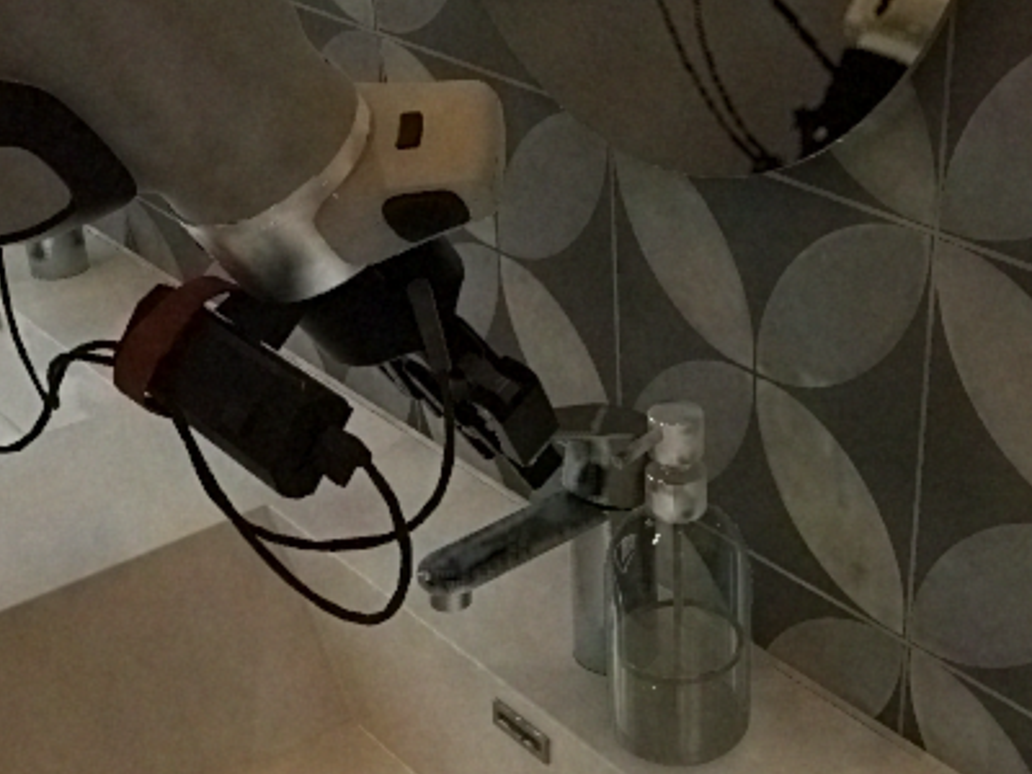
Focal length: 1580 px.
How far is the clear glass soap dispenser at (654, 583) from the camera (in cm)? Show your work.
True size ≈ 7.3 cm
Edge pixels: (603, 583), (750, 583)
Size in pixels = 750 − 603 = 147 px
Distance = focal length × true size / size in pixels = 1580 × 7.3 / 147 = 78.5 cm
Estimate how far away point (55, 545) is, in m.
0.996
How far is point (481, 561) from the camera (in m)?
0.792
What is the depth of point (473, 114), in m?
0.636
